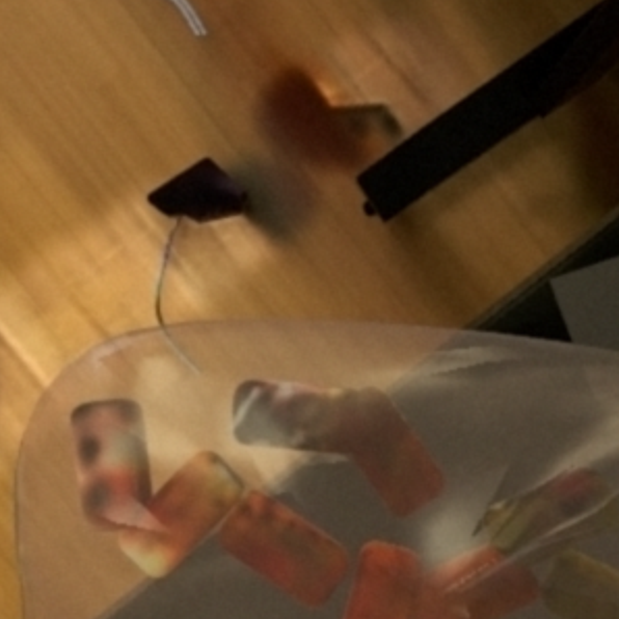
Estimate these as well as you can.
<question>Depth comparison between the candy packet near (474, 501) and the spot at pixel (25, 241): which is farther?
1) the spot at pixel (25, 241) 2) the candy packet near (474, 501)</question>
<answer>1</answer>
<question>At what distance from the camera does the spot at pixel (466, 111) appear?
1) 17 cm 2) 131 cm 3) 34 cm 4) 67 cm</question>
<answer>4</answer>
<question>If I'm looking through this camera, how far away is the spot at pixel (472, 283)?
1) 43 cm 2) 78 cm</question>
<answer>2</answer>
